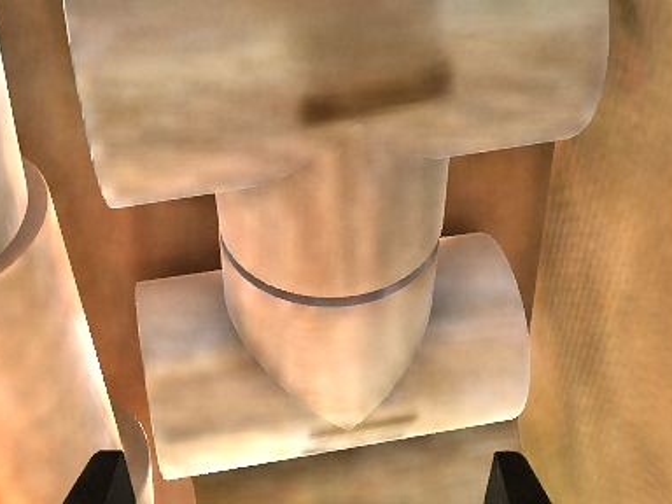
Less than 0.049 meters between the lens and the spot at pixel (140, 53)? no
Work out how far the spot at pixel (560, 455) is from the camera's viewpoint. about 0.206 meters
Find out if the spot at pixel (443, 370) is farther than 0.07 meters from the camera yes
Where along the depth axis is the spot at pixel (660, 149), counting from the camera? about 0.133 meters
